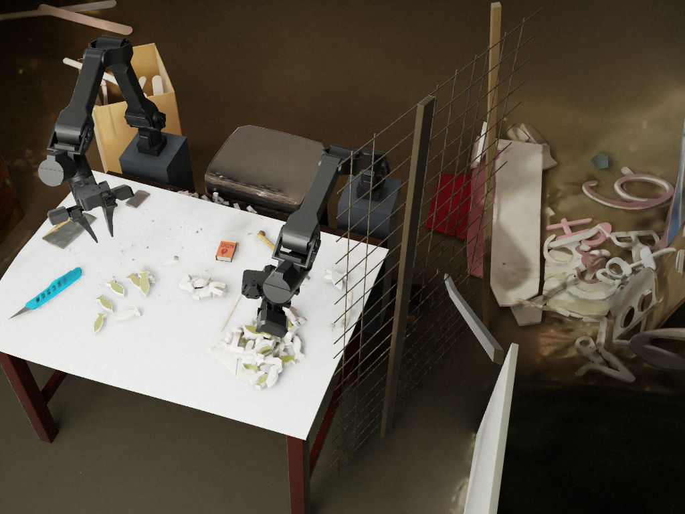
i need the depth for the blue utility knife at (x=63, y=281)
The blue utility knife at (x=63, y=281) lies at roughly 6.0 feet from the camera.
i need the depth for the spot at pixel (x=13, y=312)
The spot at pixel (x=13, y=312) lies at roughly 5.9 feet from the camera.
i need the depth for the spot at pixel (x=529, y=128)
The spot at pixel (x=529, y=128) lies at roughly 10.2 feet from the camera.
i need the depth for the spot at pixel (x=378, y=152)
The spot at pixel (x=378, y=152) lies at roughly 6.4 feet from the camera.
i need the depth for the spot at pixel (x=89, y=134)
The spot at pixel (x=89, y=134) lies at roughly 5.6 feet from the camera.
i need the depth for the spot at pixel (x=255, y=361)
The spot at pixel (x=255, y=361) lies at roughly 5.5 feet from the camera.
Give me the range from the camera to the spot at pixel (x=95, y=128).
Along the camera's viewing axis, the spot at pixel (x=95, y=128) is 8.3 feet out.
